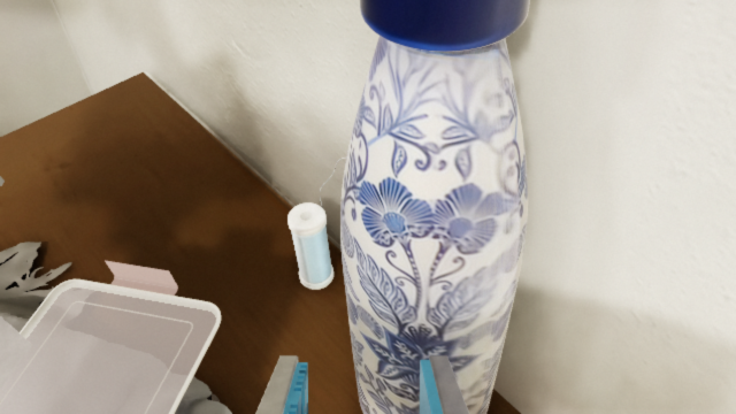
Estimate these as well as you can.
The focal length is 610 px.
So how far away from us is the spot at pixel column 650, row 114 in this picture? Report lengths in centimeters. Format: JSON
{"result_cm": 19.3}
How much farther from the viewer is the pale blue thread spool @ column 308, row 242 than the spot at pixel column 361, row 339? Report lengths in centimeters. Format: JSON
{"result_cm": 10.0}
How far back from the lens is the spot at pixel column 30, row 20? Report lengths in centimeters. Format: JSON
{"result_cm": 73.8}
